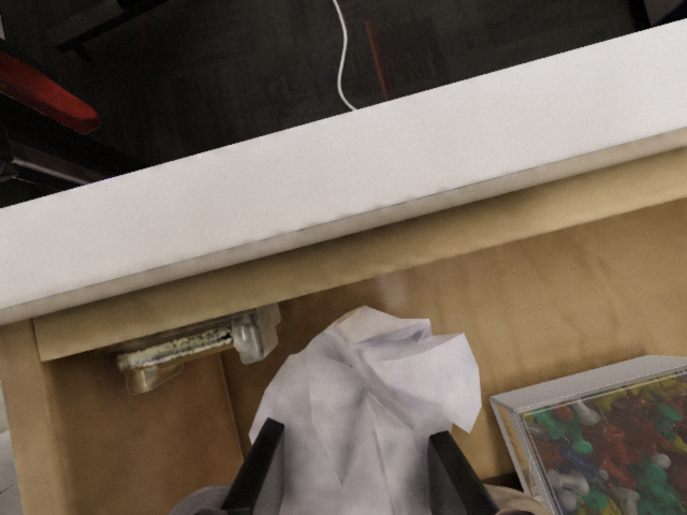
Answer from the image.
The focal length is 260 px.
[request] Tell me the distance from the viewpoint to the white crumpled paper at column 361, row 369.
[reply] It's about 85 mm away.
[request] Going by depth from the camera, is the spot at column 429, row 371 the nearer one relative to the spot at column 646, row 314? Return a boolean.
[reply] true
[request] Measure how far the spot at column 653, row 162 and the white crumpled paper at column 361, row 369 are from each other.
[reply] Straight line: 96 mm.
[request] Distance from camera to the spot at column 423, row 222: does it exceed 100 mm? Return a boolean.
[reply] false
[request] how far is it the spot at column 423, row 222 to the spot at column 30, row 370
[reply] I'd say 109 mm.
